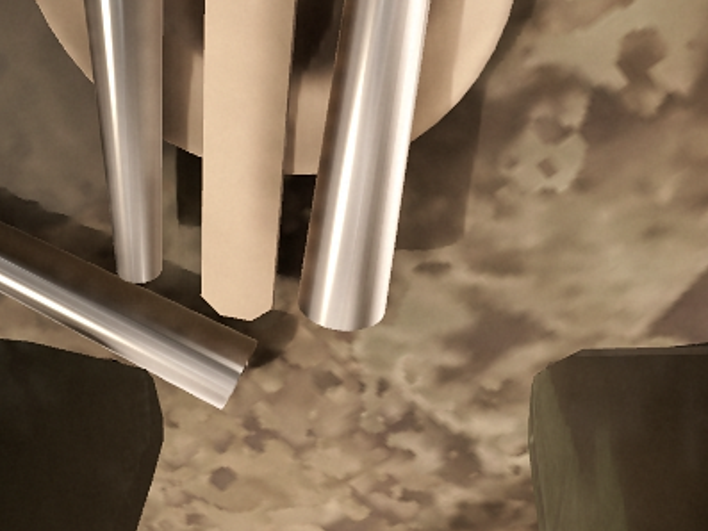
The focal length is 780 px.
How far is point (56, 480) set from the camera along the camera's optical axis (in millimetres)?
68

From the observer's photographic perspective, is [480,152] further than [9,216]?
No

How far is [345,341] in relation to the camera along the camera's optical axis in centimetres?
21.8

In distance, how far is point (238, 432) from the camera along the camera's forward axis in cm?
24.4

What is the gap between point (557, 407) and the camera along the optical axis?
0.233ft

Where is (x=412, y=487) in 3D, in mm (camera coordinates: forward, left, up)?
(246, -19, -70)

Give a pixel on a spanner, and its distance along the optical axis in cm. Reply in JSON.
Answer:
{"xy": [259, 38], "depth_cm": 16.0}

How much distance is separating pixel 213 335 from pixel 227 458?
0.06 meters

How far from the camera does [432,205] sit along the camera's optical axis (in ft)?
0.62

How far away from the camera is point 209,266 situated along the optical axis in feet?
0.63

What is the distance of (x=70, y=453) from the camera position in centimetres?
7.1

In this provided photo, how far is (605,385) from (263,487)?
21.8 centimetres

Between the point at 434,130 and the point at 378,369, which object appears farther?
the point at 378,369

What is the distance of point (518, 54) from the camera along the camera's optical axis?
0.548ft

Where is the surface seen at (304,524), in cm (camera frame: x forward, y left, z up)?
(26.3, 1.6, -8.7)

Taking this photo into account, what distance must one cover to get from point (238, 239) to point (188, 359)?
0.04 metres

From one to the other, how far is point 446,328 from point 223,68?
9.1cm

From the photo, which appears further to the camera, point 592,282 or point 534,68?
point 592,282
